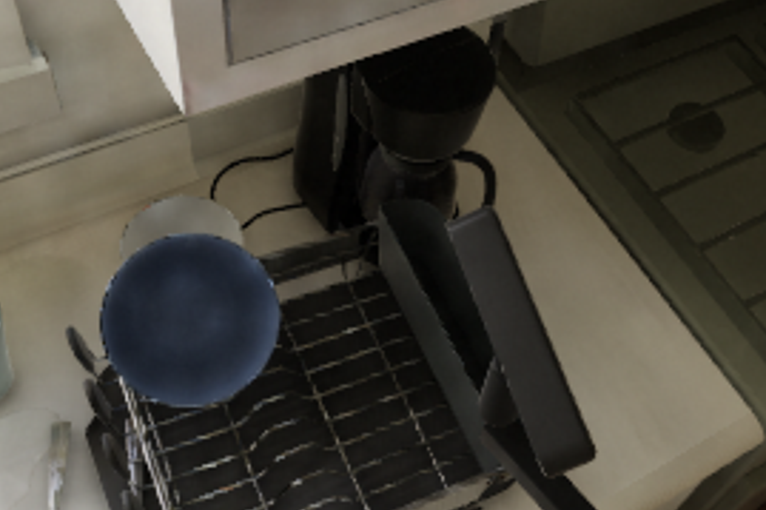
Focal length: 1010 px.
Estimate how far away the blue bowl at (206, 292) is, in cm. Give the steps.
Physical size: about 16.9 cm
Edge pixels: (100, 320), (278, 320)
Apparent size = 278 - 100 = 178 px
Distance = focal length * physical size / apparent size = 1010 * 16.9 / 178 = 95.9 cm
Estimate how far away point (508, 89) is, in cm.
141.6
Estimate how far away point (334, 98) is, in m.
1.079
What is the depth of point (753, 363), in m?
1.220
